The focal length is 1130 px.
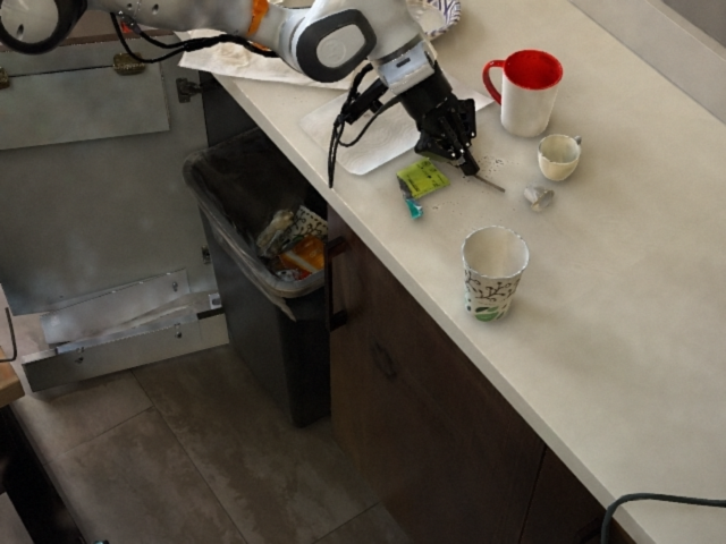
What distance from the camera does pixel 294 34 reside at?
156.0 cm

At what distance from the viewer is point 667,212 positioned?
65.35 inches

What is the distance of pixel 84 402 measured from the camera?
8.047ft

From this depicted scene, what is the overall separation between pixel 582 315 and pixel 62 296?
1300mm

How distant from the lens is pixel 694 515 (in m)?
1.36

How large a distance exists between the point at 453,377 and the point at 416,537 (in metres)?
0.60

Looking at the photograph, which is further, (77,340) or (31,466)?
(77,340)

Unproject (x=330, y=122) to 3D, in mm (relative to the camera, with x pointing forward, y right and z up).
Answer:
(1762, -50, 232)

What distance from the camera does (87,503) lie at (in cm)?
230.4

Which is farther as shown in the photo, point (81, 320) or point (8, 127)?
point (81, 320)

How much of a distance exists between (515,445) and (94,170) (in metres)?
1.04

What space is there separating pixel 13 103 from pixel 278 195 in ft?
1.79

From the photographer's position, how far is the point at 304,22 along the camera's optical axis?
154.9cm

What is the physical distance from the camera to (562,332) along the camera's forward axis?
4.996 feet

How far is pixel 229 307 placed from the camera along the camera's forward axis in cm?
240.1

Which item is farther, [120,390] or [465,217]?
[120,390]

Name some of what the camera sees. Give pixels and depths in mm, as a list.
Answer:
- small white cup (560, 154): 1707 mm
- paper cup (500, 273): 1540 mm

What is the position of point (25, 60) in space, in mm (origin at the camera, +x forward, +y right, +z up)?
(1945, -580, 363)
